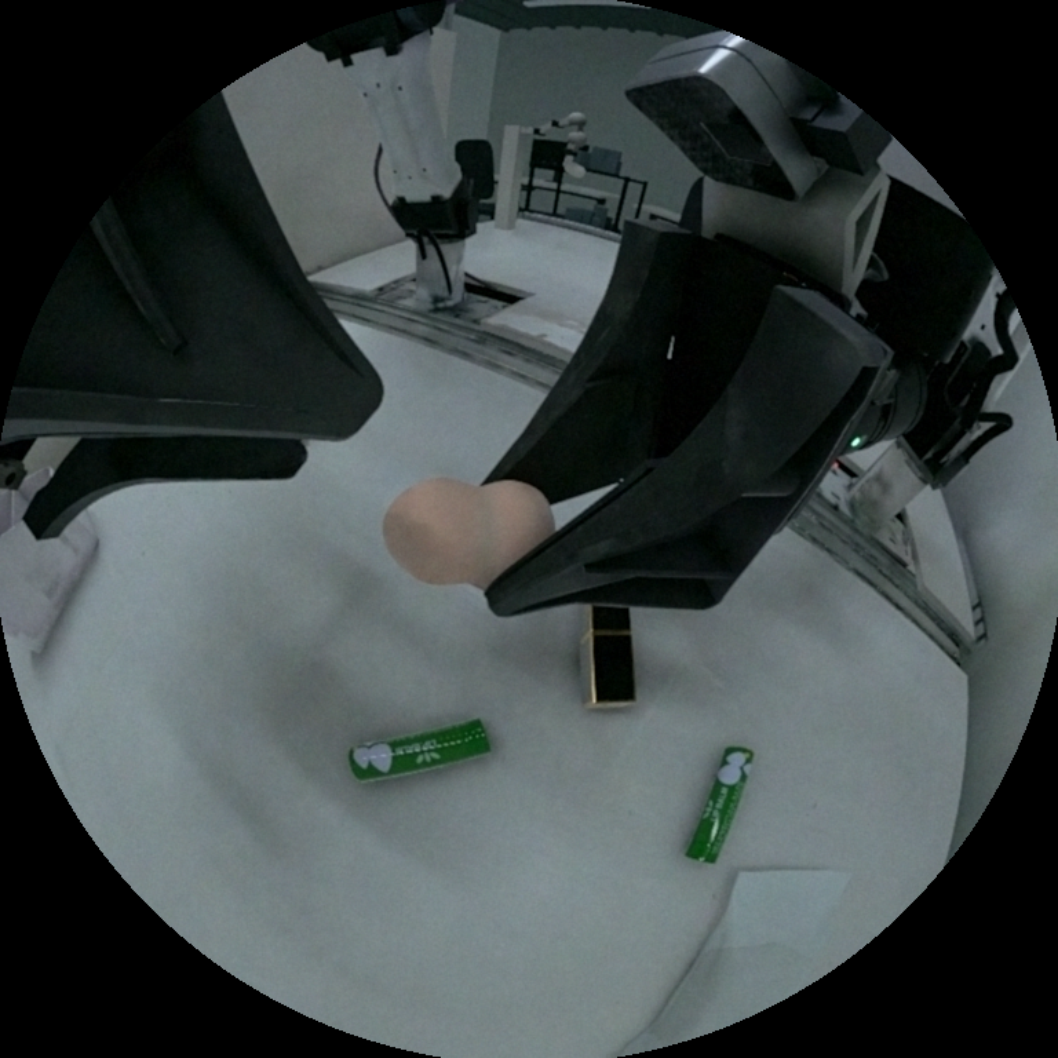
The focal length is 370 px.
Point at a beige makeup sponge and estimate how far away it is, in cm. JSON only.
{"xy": [466, 542], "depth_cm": 10.2}
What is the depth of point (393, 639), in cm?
18.8
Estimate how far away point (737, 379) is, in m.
0.063
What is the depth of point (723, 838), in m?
0.125
